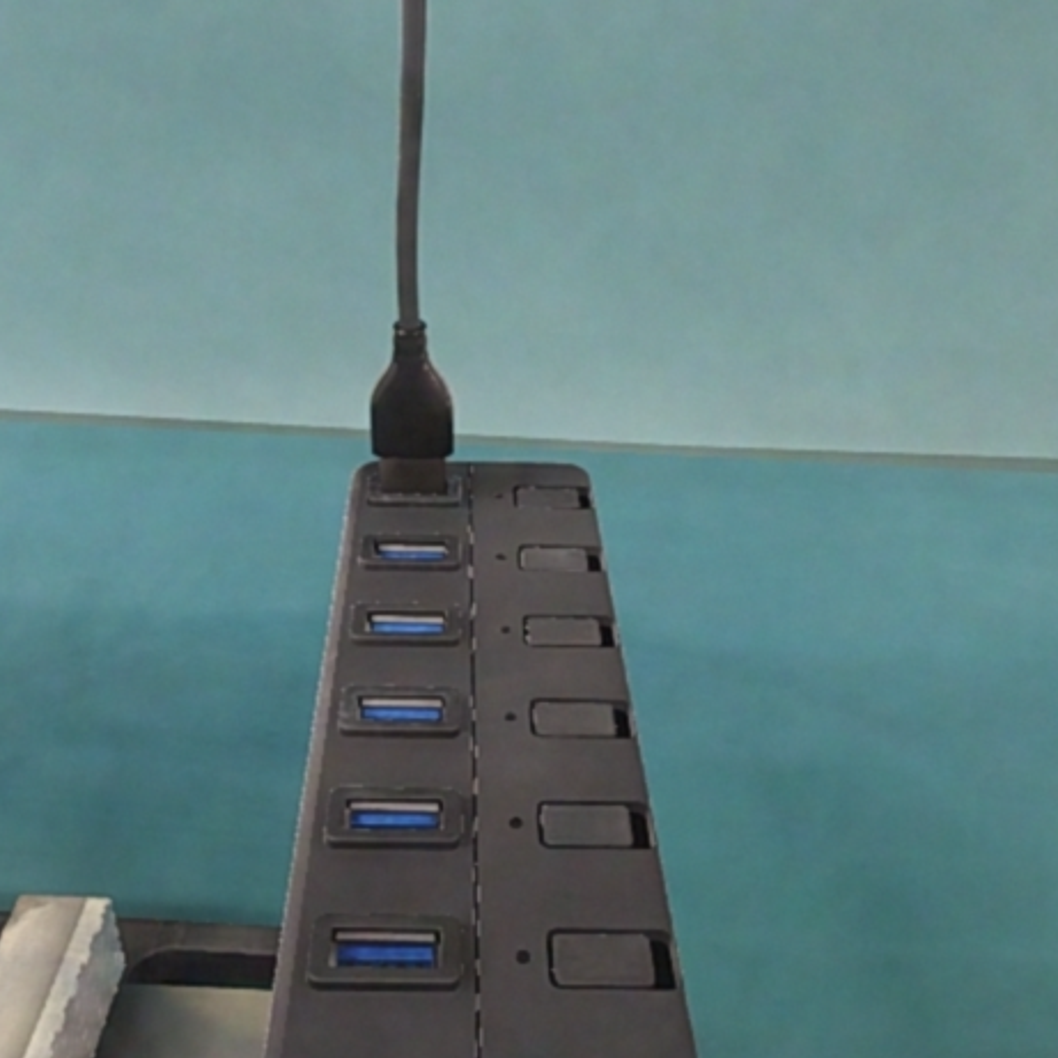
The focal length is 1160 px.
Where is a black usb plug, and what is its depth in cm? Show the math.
Location: (425, 409)
Edges: (370, 407), (453, 407)
Span in the image = 453 - 370 = 83 px
Physical span ≈ 1.5 cm
Depth = focal length * physical span / span in the image = 1160 * 1.5 / 83 = 21.0 cm
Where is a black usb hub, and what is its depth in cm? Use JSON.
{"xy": [524, 914], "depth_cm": 13.8}
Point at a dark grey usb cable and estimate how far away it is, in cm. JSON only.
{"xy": [409, 67], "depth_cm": 16.6}
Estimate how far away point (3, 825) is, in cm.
31.4
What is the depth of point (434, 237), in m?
0.461
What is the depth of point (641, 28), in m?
0.414
